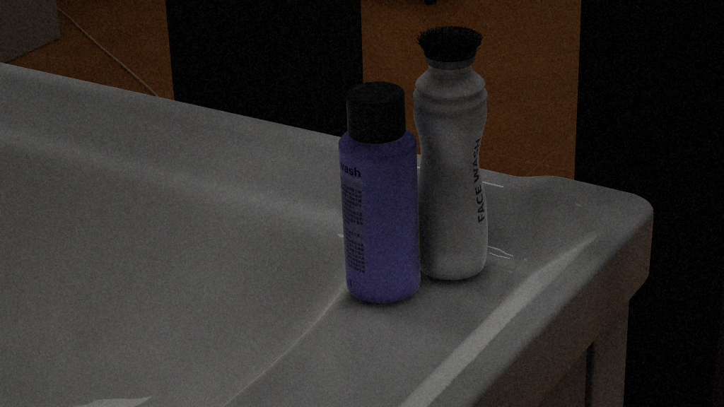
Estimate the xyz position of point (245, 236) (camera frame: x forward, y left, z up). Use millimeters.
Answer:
(952, 74, -21)

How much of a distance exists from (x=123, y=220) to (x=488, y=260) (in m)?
0.27

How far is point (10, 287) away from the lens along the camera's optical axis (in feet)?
3.36

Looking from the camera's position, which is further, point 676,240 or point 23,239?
point 676,240

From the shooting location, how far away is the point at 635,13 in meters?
1.21

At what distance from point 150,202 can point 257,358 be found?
149mm

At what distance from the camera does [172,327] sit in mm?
958

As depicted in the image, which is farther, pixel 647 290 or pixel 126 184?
pixel 647 290

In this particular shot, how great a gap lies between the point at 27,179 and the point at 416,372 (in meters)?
0.39

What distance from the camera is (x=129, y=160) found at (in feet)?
3.33

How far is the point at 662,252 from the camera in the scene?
128.7 centimetres

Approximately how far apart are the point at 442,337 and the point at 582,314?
0.08 metres

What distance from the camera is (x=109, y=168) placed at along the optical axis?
3.331 ft

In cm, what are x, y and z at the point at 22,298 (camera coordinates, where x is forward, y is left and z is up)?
(101.8, 23.1, -6.5)

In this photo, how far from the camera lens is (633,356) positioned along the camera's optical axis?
4.415 feet

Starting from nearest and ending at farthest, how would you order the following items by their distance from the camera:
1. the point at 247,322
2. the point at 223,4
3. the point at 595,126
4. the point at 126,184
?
the point at 247,322, the point at 126,184, the point at 595,126, the point at 223,4

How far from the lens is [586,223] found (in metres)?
0.85
